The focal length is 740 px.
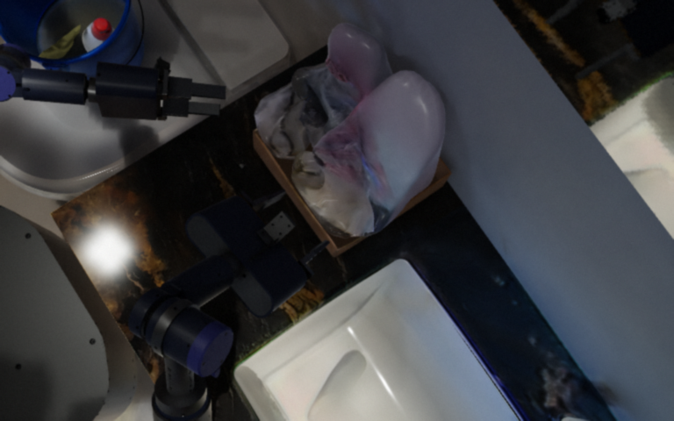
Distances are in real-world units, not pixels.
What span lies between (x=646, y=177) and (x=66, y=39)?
4.135 feet

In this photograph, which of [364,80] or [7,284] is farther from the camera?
[7,284]

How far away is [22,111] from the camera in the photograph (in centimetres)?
162.8

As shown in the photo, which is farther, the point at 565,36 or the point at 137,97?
the point at 137,97

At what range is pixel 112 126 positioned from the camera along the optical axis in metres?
1.64

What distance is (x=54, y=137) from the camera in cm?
162.2

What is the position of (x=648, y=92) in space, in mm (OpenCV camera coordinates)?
(257, -98, 614)

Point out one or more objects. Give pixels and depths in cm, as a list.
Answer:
- crumpled wrapping (291, 140): 118.6 cm
- yellow-green cloth (51, 53): 152.9 cm

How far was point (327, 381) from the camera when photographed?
4.286 feet

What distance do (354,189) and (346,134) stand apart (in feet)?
0.30

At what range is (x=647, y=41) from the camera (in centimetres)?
57.8

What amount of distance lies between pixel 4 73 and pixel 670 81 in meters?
0.88

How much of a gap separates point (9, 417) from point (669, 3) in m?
1.51

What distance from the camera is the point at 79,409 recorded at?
1.58 metres

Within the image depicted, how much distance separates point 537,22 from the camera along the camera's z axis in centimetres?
70.2

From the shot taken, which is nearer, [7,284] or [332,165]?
[332,165]

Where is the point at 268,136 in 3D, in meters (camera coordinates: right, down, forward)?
(-0.108, -0.116, 1.165)

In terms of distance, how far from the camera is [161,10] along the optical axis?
1.69 m
